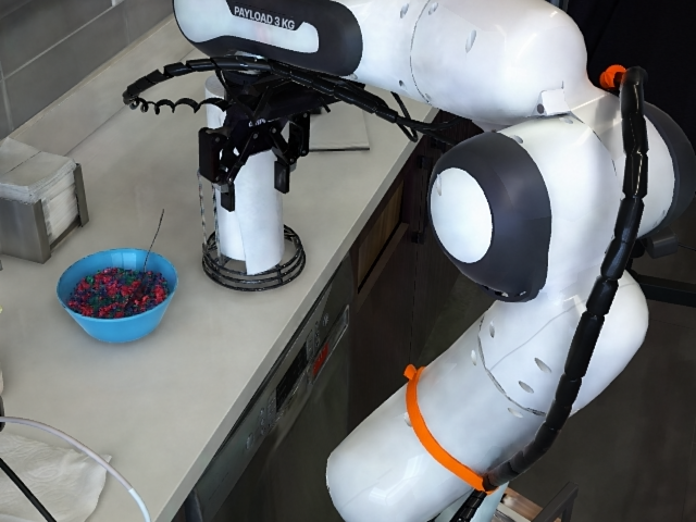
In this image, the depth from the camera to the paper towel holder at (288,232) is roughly 1.70 meters.
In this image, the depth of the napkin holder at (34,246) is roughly 1.63 meters.
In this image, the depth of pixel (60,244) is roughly 1.69 meters.
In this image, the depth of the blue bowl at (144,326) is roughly 1.48 meters.
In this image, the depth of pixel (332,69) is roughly 0.84 meters.
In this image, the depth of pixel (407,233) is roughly 2.20 meters.
